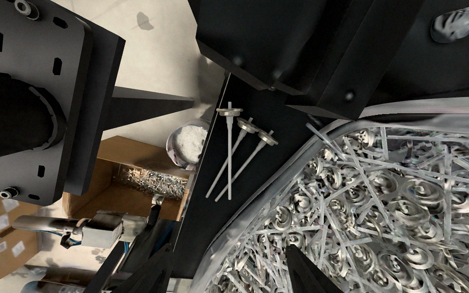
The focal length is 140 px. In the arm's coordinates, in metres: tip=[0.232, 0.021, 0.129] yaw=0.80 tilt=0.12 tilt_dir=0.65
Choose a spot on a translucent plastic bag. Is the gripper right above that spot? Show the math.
Translucent plastic bag: pixel (457, 114)
Going straight down, the gripper lands at: (222, 171)
Offset right in the picture ~ 0.230 m
Offset up in the picture ~ 0.088 m
Picture right, in the arm's axes = (cos(yaw), sin(yaw)) = (cos(0.80), sin(0.80)) = (0.697, 0.717)
Picture up, in the arm's axes = (-sin(yaw), cos(yaw)) = (-0.717, 0.697)
Move = offset right * picture right + offset up * picture up = 0.230 * (0.697, 0.717) + 0.088 * (-0.717, 0.697) = (0.097, 0.226) m
Goal = tip + move = (0.232, 0.021) + (0.097, 0.226) = (0.329, 0.247) m
Length of the move = sqrt(0.097**2 + 0.226**2) = 0.246 m
Lined up (within 0.02 m)? 0.246 >= 0.02, so no
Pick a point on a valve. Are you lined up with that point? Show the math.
Valve: pixel (235, 112)
Going straight down, the gripper lands at: (222, 171)
Offset right in the picture ~ 0.015 m
Offset up in the picture ~ 0.087 m
Picture right, in the arm's axes = (cos(yaw), sin(yaw)) = (cos(0.80), sin(0.80)) = (0.697, 0.717)
Picture up, in the arm's axes = (-sin(yaw), cos(yaw)) = (-0.717, 0.697)
Move = offset right * picture right + offset up * picture up = 0.015 * (0.697, 0.717) + 0.087 * (-0.717, 0.697) = (-0.052, 0.071) m
Goal = tip + move = (0.232, 0.021) + (-0.052, 0.071) = (0.180, 0.092) m
Length of the move = sqrt((-0.052)**2 + 0.071**2) = 0.088 m
Lined up (within 0.02 m)? 0.088 >= 0.02, so no
